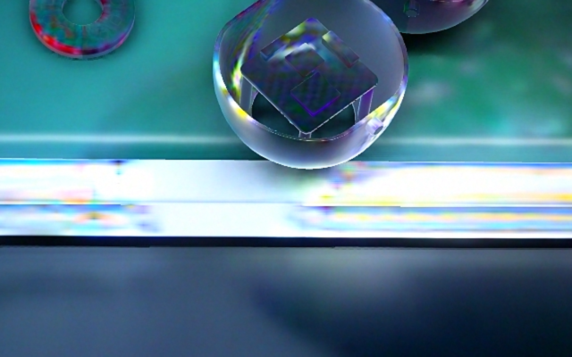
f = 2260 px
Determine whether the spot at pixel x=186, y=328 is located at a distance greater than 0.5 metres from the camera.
yes
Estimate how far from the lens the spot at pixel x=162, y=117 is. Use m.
0.861
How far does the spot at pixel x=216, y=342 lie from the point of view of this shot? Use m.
0.824
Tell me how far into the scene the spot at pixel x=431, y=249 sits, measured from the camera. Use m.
0.850
